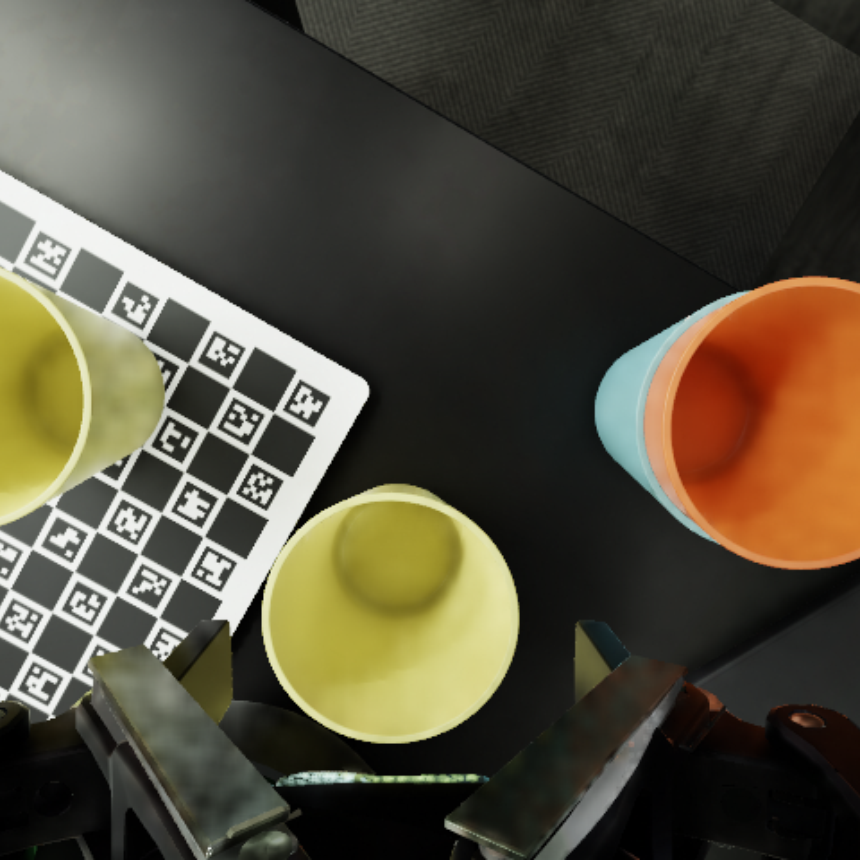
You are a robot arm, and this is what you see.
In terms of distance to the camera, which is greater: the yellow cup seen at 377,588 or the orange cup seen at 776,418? Of the yellow cup seen at 377,588 and the orange cup seen at 776,418, the more remote from the camera is the yellow cup.
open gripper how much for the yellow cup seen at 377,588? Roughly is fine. A grasp on the yellow cup seen at 377,588 requires a jaw opening of about 8 cm.
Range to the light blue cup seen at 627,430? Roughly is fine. As far as I can tell, the light blue cup seen at 627,430 is 20 cm from the camera.
